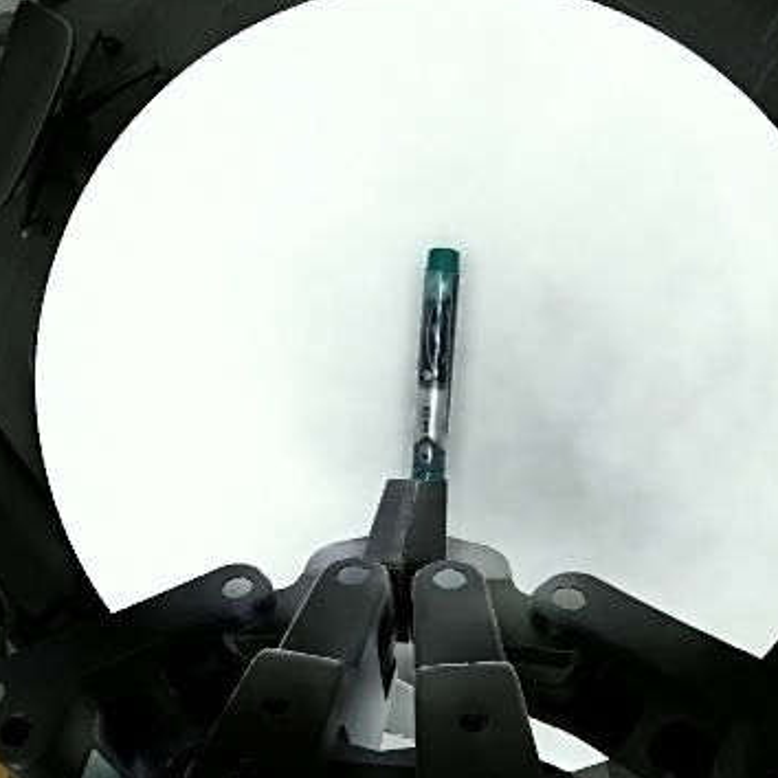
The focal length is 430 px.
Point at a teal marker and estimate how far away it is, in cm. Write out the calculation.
Position in the image: (438, 286)
Endpoints: (428, 470), (444, 248)
Apparent span = √((444 − 428)² + (470 − 248)²) = 223 px
Actual span ≈ 9.5 cm
Depth = focal length × actual span ÷ apparent span = 430 × 9.5 ÷ 223 = 18.3 cm
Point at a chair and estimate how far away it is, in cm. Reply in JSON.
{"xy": [62, 126], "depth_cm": 59.7}
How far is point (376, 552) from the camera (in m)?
0.08
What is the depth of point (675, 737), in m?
0.05
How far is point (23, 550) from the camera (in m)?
0.54
